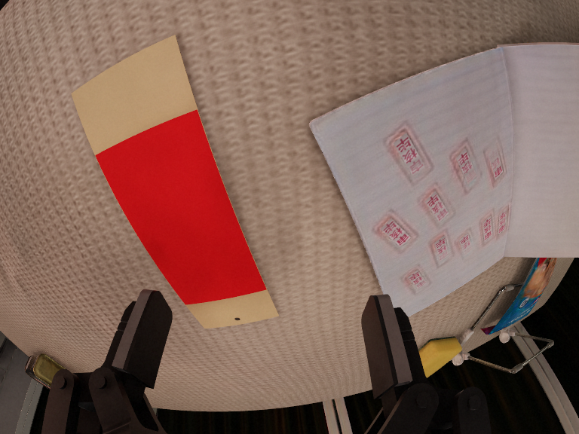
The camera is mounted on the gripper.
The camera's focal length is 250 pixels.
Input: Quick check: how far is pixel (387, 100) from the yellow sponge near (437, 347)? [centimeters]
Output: About 31.8 cm
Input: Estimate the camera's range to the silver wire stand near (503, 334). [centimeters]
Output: About 33.4 cm
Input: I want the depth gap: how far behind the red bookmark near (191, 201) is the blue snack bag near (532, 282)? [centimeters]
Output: About 7.9 cm
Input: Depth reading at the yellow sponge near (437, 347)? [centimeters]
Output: About 26.7 cm
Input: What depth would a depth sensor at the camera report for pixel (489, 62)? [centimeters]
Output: About 10.1 cm
